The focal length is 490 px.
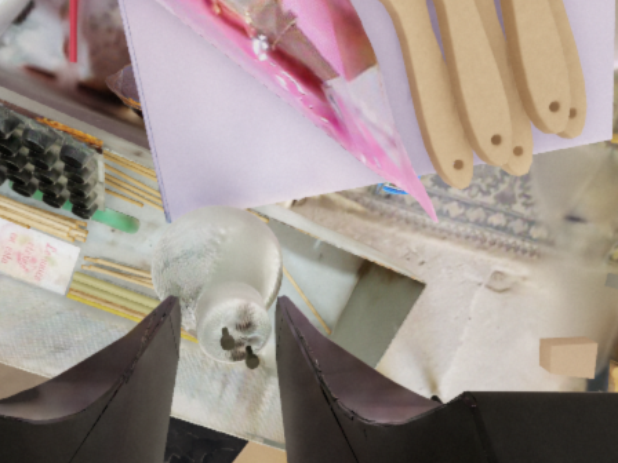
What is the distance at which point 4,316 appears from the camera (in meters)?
0.317

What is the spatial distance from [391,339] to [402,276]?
0.046 m

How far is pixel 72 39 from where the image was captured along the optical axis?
0.286 m

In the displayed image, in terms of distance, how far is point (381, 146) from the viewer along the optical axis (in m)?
0.207

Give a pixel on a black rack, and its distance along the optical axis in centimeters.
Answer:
[71,172], 28.7 centimeters

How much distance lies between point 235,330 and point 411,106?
12.8 centimetres

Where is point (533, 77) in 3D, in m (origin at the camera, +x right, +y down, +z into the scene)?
(0.085, -0.059, 0.205)

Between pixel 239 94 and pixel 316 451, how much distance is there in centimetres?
14.8

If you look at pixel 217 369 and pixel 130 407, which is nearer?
pixel 130 407

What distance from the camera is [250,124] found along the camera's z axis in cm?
20.1

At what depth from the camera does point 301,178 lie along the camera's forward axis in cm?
21.1

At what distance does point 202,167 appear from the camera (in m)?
0.200

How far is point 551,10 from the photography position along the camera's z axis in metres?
0.210

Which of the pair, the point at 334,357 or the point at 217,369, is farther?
the point at 217,369

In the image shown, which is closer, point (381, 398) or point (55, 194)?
point (381, 398)

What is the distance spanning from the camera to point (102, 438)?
70mm

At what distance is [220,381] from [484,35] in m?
0.290

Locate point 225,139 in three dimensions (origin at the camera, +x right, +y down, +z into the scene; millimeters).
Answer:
(-35, -38, 200)
